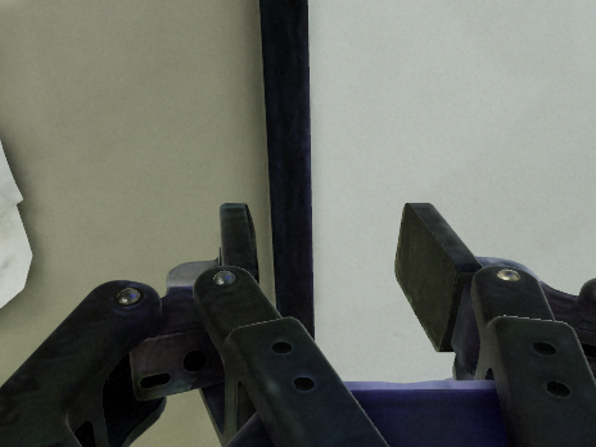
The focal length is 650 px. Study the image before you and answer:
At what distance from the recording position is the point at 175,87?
286 mm

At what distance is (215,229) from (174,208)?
0.02m

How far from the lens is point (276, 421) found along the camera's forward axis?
0.08 meters

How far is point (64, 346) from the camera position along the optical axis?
10.0 cm

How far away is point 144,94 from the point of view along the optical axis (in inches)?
11.22

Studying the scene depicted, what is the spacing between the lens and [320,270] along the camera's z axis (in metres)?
0.33

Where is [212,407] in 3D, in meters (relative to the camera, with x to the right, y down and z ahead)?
(-0.017, 0.036, 0.122)

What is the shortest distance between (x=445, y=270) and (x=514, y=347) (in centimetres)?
4.4

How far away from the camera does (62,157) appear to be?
0.29 m

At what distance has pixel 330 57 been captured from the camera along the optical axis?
0.28 m

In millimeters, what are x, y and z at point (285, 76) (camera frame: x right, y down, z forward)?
(-7, -61, 277)

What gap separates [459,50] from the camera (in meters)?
0.29

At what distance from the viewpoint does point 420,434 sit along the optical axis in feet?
0.30

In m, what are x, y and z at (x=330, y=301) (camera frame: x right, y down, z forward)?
(0.015, 0.040, 0.334)

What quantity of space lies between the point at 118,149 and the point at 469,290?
20.2cm
